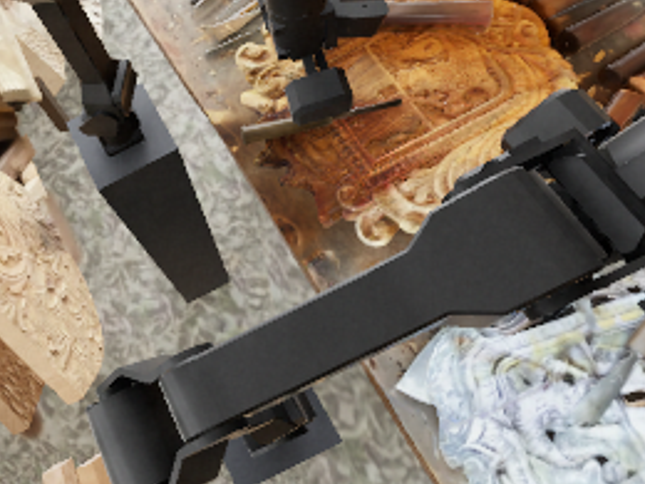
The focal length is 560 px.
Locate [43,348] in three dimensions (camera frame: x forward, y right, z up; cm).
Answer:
(127.7, -68.4, -27.1)

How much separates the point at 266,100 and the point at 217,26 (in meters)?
0.20

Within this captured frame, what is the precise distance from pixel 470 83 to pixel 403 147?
12.2cm

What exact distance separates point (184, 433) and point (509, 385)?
0.50 metres

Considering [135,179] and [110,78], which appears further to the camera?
[135,179]

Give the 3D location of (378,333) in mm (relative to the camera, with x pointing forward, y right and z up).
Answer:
(306, 24, -46)

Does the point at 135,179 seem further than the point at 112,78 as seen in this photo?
Yes

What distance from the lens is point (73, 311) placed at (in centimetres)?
145.3

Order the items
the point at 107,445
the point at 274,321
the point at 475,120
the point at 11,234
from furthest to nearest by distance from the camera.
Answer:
1. the point at 11,234
2. the point at 475,120
3. the point at 107,445
4. the point at 274,321

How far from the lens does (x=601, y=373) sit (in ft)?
2.42

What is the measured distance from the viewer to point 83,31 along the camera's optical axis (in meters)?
0.58

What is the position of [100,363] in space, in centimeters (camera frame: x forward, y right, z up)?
(147.1, -61.0, -34.3)

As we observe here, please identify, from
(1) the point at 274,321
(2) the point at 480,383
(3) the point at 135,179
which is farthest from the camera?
(3) the point at 135,179

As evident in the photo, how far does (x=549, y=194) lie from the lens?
32.3 cm

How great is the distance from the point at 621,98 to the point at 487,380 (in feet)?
1.34

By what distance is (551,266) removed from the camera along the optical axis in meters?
0.31

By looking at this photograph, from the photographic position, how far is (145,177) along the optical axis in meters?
0.84

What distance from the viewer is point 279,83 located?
79.5 cm

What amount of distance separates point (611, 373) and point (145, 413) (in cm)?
56.3

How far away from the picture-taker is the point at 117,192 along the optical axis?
0.84 metres

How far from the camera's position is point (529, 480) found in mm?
718

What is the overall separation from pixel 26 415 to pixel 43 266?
0.39 m

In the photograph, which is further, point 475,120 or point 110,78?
point 475,120
